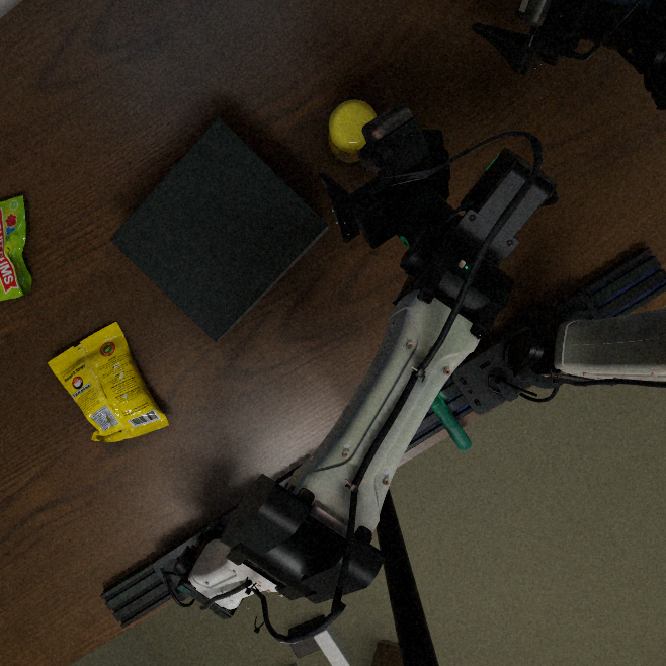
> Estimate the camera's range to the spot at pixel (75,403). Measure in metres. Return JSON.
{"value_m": 0.749}
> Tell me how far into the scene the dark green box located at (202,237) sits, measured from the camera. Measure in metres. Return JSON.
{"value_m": 0.637}
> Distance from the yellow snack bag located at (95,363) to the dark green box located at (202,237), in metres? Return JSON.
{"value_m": 0.246}
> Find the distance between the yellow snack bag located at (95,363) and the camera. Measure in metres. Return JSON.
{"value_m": 0.715}
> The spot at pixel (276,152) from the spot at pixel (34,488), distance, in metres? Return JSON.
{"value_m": 0.605}
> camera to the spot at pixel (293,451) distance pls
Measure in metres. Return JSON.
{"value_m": 0.760}
